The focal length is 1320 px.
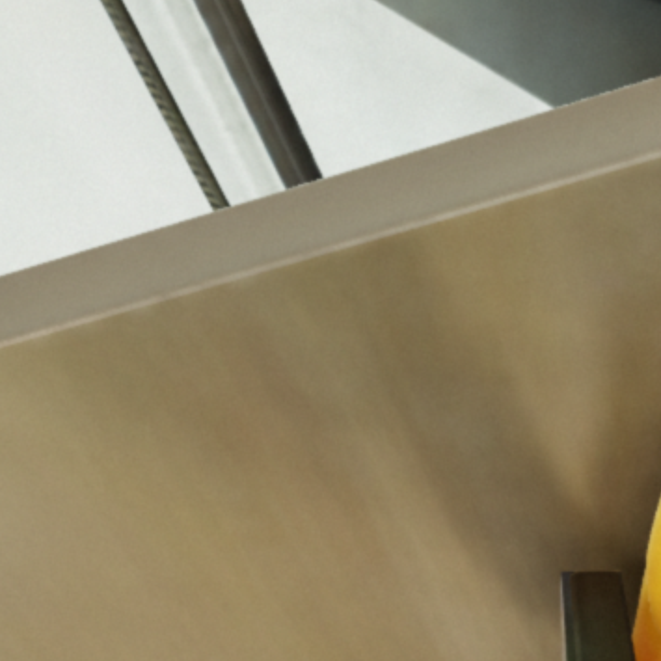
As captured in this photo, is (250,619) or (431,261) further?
(250,619)

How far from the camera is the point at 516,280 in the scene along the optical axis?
0.141 m

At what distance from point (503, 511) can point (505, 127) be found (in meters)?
0.047

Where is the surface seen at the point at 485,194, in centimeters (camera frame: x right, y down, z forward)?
(1.6, -1.4, 13.6)

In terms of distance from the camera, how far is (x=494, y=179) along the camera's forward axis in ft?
0.452

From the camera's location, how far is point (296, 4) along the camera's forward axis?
2.904 feet

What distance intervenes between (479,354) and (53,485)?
56 mm

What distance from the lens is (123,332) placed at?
150mm

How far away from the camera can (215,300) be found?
5.75 inches

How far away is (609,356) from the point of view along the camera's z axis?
5.73 inches

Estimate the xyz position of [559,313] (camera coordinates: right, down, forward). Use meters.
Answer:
(0.025, -0.002, 0.143)

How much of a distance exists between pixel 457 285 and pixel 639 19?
0.041m

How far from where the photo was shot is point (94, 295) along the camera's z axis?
0.152 meters

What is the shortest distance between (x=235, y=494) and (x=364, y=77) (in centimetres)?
77.2

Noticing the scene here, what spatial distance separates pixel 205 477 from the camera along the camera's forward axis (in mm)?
163

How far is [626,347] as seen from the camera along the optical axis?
14.5 centimetres

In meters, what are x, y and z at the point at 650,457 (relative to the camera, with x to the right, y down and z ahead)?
(0.038, 0.015, 0.154)

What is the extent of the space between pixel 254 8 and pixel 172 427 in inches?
30.07
